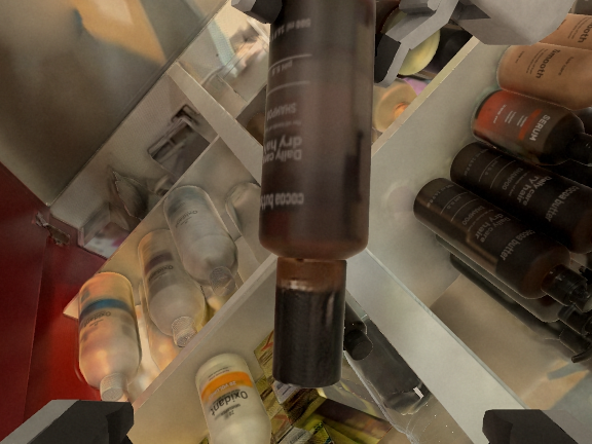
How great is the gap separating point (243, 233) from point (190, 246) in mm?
129

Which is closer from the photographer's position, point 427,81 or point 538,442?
point 538,442

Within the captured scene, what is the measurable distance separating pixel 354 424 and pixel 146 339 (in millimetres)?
448

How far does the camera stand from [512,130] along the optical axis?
45.4 centimetres

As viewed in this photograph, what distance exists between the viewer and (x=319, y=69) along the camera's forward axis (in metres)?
0.15

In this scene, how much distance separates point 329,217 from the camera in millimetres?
145

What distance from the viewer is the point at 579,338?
18.14 inches

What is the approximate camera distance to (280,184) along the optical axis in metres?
0.15

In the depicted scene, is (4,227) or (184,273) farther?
(4,227)

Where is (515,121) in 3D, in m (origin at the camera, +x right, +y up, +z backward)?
(0.237, 0.108, -0.451)

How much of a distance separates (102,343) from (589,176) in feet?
2.26

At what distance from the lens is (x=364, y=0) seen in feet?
0.51

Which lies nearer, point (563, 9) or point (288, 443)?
point (563, 9)

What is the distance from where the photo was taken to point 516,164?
18.21 inches

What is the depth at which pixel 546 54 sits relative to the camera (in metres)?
0.43

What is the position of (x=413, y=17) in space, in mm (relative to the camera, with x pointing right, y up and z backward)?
(52, 90, -185)

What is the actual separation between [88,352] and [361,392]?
16.25 inches
